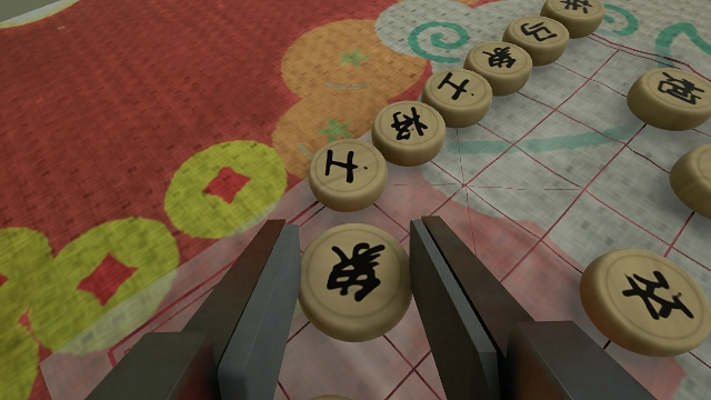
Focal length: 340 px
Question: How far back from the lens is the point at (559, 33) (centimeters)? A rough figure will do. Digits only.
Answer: 16

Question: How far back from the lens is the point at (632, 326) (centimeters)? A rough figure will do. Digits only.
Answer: 9

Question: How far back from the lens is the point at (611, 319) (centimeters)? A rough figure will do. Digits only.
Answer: 9

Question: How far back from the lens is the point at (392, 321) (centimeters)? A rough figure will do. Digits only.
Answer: 7

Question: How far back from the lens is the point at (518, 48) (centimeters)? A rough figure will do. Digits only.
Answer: 15

